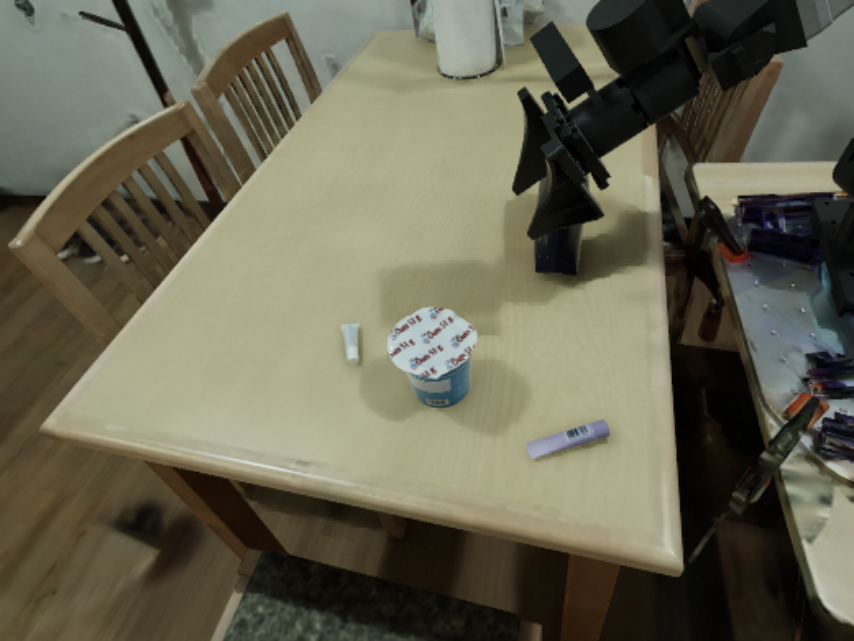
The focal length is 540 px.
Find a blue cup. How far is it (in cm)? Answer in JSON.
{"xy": [437, 332], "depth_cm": 61.5}
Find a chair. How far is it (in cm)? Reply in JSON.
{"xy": [36, 252], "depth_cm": 84.9}
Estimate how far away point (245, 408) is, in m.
0.67
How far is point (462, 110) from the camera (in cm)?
116.0
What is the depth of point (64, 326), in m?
1.98
